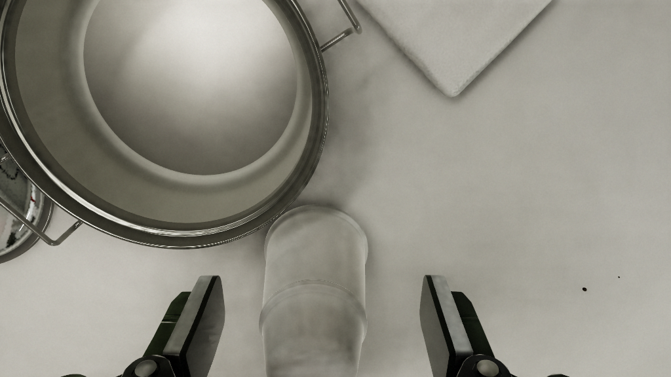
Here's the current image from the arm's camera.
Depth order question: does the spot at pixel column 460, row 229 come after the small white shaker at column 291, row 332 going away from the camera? Yes.
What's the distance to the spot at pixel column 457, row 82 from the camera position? 6.1 inches.
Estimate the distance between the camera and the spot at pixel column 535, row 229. 7.6 inches.
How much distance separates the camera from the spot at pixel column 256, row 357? 8.7 inches.
